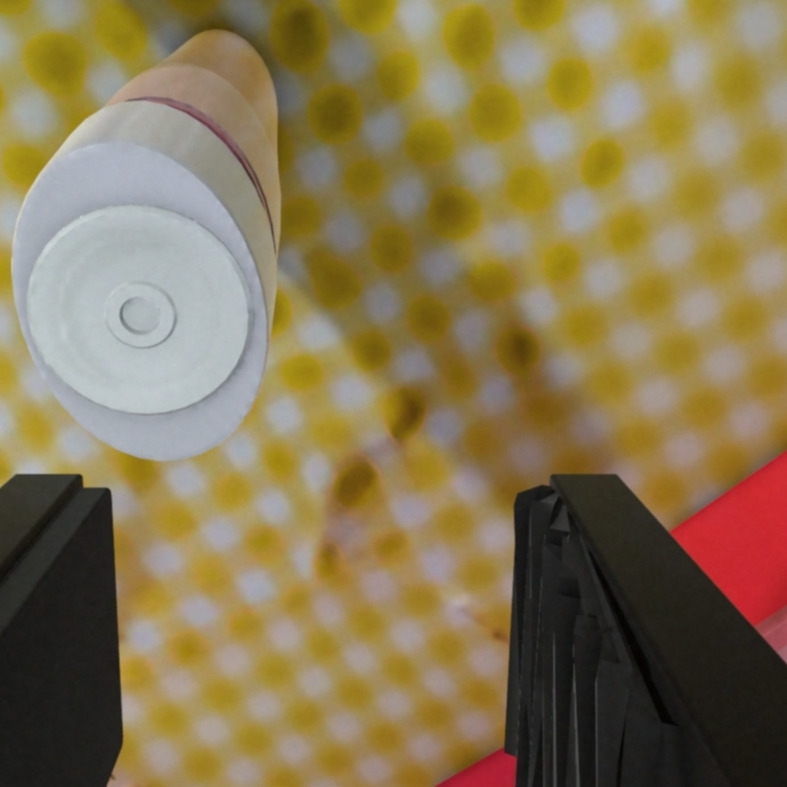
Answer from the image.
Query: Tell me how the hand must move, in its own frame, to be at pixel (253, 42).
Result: 0.021 m left, 0.069 m up, 0.179 m forward.
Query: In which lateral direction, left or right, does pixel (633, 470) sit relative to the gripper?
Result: Right.
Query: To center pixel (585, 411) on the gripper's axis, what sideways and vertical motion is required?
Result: 0.067 m right, 0.027 m down.
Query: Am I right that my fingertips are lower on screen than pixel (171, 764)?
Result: No.
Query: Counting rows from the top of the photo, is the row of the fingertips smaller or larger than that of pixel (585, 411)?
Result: Larger.
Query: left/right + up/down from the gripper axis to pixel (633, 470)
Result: 0.082 m right, 0.044 m down.
